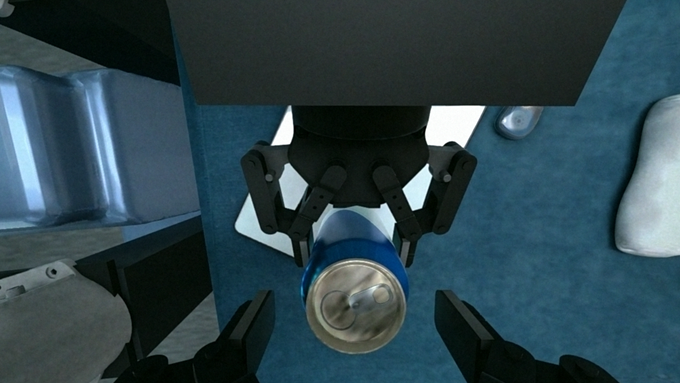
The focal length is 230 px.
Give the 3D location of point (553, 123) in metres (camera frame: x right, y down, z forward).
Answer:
(0.275, -0.088, 0.298)

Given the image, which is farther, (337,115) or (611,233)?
(611,233)

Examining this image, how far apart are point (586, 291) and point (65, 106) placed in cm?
76.2

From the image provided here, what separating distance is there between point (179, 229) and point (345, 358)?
18.31 inches

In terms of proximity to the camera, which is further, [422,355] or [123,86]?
[123,86]

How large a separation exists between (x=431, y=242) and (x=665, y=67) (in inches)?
14.18

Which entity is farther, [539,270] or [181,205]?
[181,205]

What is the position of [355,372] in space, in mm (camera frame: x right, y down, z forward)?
(23, 264, 344)

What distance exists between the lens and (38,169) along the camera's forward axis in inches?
11.49

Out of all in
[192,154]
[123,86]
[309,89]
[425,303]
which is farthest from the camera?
[123,86]

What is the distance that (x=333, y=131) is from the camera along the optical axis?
102 millimetres

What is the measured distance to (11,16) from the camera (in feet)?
1.049

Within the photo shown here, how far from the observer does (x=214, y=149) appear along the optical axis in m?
0.306

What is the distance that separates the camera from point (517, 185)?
309 millimetres

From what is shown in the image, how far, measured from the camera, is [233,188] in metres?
0.312

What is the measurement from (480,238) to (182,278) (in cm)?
51.1

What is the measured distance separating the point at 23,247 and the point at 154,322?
139.7cm

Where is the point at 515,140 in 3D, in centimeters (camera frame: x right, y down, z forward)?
(22.8, -6.6, 30.1)

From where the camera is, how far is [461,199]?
14.7cm

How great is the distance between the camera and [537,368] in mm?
79

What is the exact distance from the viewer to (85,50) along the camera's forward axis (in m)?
0.416

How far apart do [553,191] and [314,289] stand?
351mm

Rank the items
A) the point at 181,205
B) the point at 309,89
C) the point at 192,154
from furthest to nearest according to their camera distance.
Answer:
1. the point at 181,205
2. the point at 192,154
3. the point at 309,89
